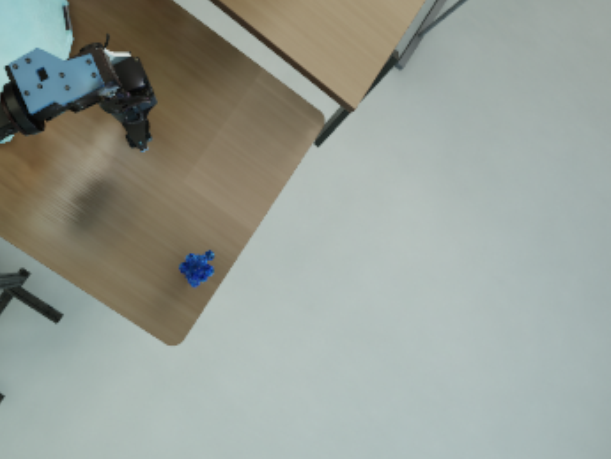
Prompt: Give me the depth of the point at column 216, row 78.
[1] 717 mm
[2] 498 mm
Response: [1] 717 mm

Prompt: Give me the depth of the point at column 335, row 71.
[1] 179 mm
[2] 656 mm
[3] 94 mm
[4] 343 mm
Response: [2] 656 mm

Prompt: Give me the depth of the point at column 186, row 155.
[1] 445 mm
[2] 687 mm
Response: [2] 687 mm

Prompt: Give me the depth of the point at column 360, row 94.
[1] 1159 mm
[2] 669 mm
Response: [2] 669 mm

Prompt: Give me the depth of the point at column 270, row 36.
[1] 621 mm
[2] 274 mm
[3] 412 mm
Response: [1] 621 mm

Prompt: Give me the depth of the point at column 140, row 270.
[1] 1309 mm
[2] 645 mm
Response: [2] 645 mm

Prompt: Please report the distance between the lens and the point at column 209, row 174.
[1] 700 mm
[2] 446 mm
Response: [1] 700 mm

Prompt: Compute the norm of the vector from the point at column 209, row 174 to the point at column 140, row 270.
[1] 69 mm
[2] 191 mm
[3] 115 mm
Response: [2] 191 mm

